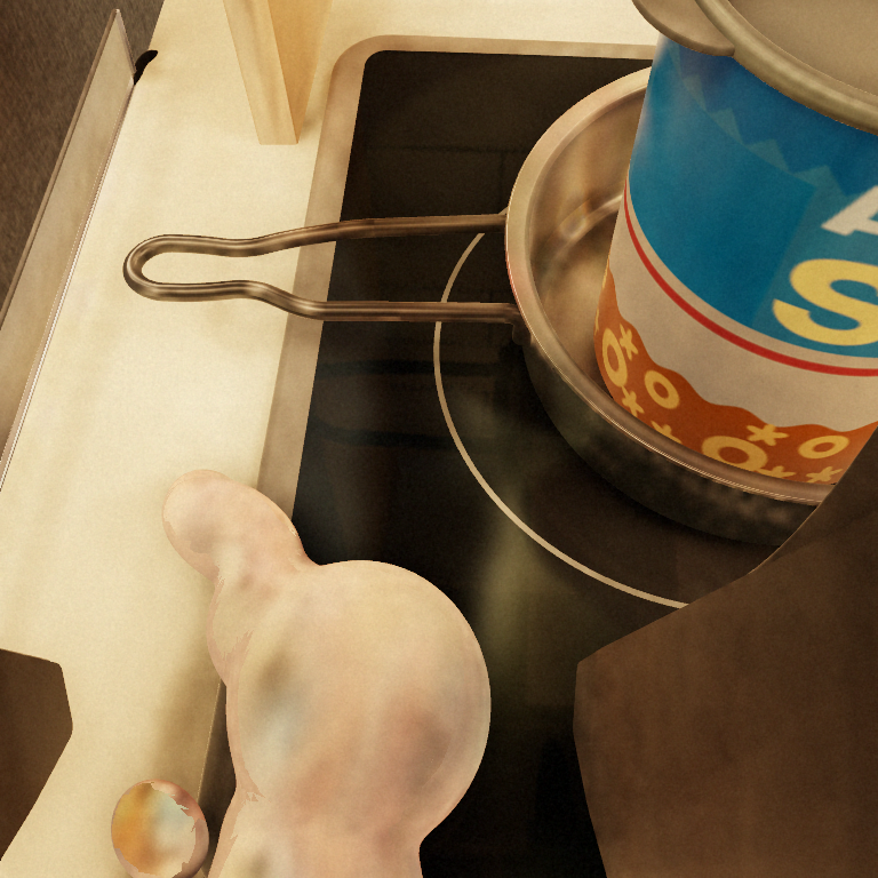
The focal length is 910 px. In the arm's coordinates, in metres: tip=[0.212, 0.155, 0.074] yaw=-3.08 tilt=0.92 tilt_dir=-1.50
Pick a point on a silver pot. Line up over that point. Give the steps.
Silver pot: at (550, 282)
Spot straight below the gripper: (337, 727)
Error right in the image: about 0.038 m
Error up in the image: about 0.088 m
Image right, in the arm's axes = (cos(yaw), sin(yaw)) = (cos(-3.08), sin(-3.08)) = (-0.998, -0.062)
Image up, in the arm's axes = (-sin(yaw), cos(yaw)) = (0.062, -0.998)
Move = error right * image right + error up * image up = 0.038 * (-0.998, -0.062) + 0.088 * (0.062, -0.998) = (-0.032, -0.090) m
New position = tip + move = (0.212, 0.155) + (-0.032, -0.090) = (0.180, 0.065) m
Distance to move = sqrt((-0.032)^2 + (-0.090)^2) = 0.096 m
Lined up before the move (within 0.02 m)? 0.096 >= 0.02, so no
